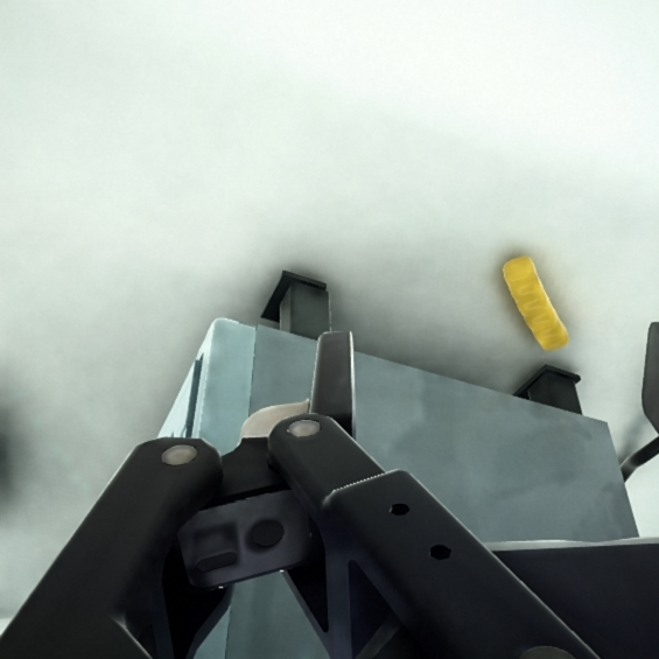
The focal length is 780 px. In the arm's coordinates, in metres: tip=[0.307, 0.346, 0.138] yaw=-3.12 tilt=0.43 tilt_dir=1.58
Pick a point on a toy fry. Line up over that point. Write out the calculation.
Toy fry: pixel (537, 317)
Where the gripper would land: (445, 76)
Error right in the image ≈ 0.042 m
Error up in the image ≈ -0.108 m
Image right, in the arm's axes = (cos(yaw), sin(yaw)) = (cos(-3.12), sin(-3.12)) = (-1.000, -0.022)
Image up, in the arm's axes = (-sin(yaw), cos(yaw)) = (0.022, -1.000)
Move = error right × image right + error up × image up = 0.042 × (-1.000, -0.022) + (-0.108) × (0.022, -1.000) = (-0.044, 0.107) m
New position = tip + move = (0.307, 0.346) + (-0.044, 0.107) = (0.263, 0.453) m
Length of the move = √((-0.044)² + 0.107²) = 0.116 m
Lined up before moving (within 0.02 m)? 0.116 ≥ 0.02, so no
